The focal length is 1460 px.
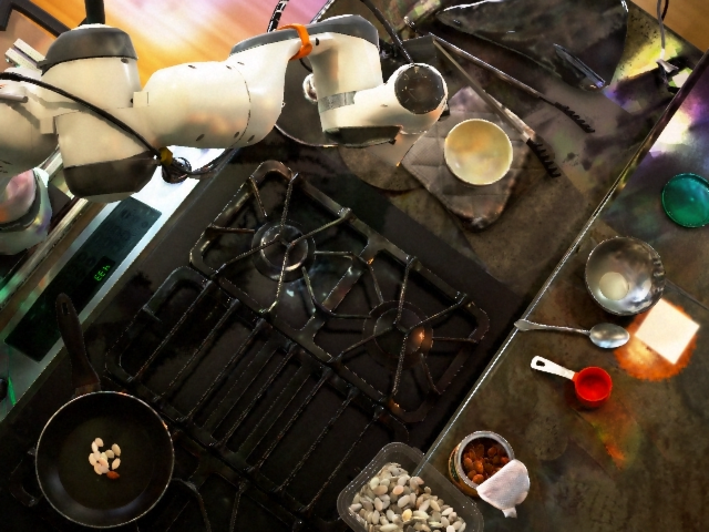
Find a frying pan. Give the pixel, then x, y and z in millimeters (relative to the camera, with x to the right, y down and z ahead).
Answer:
(84, 493), at (-398, 336, 2161)

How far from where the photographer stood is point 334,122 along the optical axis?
2.005 metres

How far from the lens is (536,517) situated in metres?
2.120

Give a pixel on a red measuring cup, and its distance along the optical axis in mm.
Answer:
(587, 386), 2177 mm

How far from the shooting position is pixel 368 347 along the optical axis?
232.6 centimetres

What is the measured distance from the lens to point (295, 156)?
2.406m

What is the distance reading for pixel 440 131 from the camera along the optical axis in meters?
2.441

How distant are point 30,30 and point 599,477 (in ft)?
4.000

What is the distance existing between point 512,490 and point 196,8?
177.5 cm

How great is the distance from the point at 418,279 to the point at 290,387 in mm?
280

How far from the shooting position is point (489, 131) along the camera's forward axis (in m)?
2.403

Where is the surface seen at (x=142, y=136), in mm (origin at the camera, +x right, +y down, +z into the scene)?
(-256, -156, 1765)

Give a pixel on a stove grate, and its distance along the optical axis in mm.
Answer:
(191, 428), 2235 mm

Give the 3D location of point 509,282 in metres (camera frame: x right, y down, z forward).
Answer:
(0.253, 0.026, 2.394)

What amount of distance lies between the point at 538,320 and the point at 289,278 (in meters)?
0.410

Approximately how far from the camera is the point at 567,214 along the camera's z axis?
243.9 centimetres

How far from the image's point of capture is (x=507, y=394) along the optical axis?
2166 mm

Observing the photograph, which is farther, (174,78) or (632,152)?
(632,152)

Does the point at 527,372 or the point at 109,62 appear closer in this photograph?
the point at 109,62

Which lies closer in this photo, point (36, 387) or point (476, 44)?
point (36, 387)
